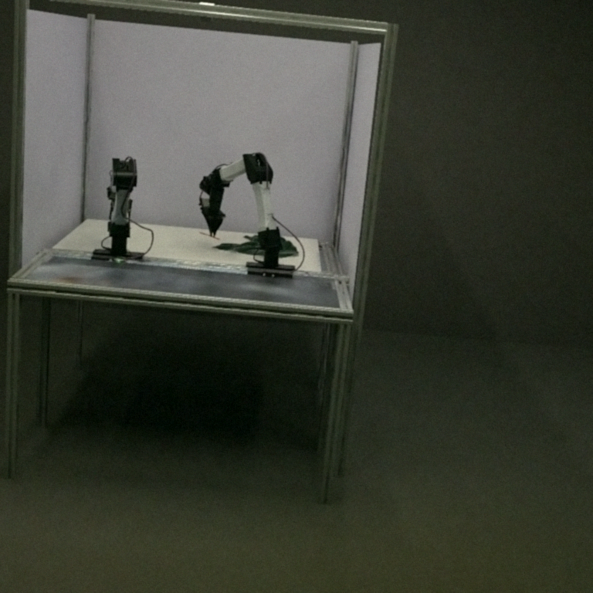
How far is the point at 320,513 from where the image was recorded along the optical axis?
11.476ft

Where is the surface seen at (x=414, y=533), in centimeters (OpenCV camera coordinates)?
(42.1, 84.8, 341.5)

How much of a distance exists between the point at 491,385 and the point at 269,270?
181.9 centimetres

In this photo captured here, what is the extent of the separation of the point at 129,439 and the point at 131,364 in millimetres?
953

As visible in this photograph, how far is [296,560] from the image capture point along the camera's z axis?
124.40 inches

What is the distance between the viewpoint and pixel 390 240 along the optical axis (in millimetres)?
5776

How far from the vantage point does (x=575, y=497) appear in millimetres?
3834

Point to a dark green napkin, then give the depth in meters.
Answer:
[245,249], 4.166 meters

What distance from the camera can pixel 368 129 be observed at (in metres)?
3.575

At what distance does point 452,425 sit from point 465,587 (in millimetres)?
1431

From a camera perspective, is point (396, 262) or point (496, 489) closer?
point (496, 489)

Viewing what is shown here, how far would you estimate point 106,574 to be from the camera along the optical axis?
2.978m

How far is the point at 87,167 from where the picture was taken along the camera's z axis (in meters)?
4.514

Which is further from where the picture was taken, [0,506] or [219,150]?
[219,150]

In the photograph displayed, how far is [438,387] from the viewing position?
4.993m

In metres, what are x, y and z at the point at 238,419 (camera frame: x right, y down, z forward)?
(-0.259, 0.555, 4.308)

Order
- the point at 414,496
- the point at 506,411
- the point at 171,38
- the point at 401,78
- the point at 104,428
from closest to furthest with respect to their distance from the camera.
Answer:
the point at 414,496 → the point at 104,428 → the point at 171,38 → the point at 506,411 → the point at 401,78

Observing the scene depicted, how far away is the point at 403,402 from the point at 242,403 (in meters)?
0.813
